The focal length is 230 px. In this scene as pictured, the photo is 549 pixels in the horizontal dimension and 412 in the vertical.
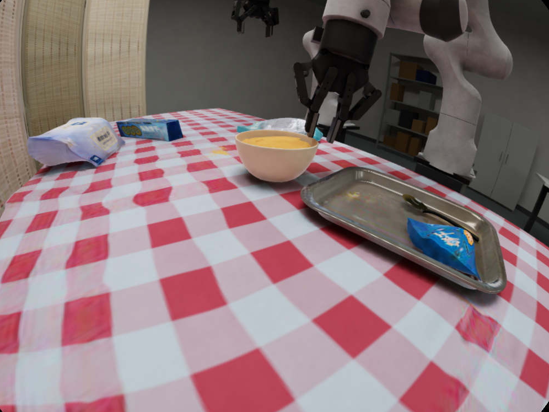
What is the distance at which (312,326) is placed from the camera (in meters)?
0.137

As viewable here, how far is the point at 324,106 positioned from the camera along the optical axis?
0.782 meters

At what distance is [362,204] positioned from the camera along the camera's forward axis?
0.951 ft

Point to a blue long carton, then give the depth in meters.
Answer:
(150, 132), 0.517 meters

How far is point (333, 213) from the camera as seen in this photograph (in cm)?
22.9

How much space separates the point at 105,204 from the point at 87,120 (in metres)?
0.358

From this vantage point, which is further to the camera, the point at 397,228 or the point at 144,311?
the point at 397,228

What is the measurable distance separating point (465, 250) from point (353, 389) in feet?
0.569

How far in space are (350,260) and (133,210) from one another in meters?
0.240

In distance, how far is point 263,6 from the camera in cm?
49.9

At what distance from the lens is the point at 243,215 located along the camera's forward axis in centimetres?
24.9

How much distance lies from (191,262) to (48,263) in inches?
5.92

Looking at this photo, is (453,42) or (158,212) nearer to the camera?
(158,212)

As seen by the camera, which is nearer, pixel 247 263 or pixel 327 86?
pixel 247 263

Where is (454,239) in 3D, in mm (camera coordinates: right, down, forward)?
(178, 33, 182)

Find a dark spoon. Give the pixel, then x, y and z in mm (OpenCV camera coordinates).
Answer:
(408, 198), at (194, -11, 299)

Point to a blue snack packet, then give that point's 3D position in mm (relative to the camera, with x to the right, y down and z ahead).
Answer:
[458, 255], at (178, 48, 174)

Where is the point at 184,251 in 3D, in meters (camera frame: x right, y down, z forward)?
(-0.078, 0.039, 0.191)

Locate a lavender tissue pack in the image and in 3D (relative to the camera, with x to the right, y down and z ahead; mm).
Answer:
(81, 131), at (-398, -154, 351)

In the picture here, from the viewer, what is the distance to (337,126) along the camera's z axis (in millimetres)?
312

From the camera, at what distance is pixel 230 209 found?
25.9cm
